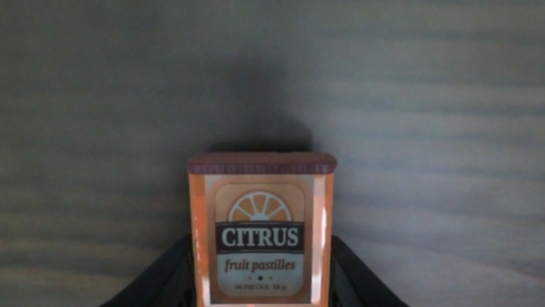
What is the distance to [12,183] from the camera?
10.4 centimetres

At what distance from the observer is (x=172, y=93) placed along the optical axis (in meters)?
0.10

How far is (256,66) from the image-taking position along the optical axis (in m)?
0.10

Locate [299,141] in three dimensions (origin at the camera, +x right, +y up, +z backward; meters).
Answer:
(0.008, 0.004, -0.102)

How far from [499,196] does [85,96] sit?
137 mm

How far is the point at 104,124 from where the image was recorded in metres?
0.10

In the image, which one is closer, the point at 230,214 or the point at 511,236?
the point at 230,214

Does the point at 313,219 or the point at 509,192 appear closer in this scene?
the point at 313,219

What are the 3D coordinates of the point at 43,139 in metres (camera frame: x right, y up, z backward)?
(-0.072, 0.004, -0.101)

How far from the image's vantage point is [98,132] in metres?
0.10

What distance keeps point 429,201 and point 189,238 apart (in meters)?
0.08

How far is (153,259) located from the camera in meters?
0.11

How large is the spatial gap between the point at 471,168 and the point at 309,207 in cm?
6.0

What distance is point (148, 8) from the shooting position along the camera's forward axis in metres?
0.09

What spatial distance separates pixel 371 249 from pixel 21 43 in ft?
0.42

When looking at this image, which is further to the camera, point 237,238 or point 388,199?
point 388,199

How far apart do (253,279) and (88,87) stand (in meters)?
0.07

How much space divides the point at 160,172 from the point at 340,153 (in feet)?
0.19

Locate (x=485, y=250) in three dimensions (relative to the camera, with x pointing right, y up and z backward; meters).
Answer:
(0.074, -0.034, -0.112)

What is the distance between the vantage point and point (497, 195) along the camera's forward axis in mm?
107

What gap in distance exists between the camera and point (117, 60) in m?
0.10
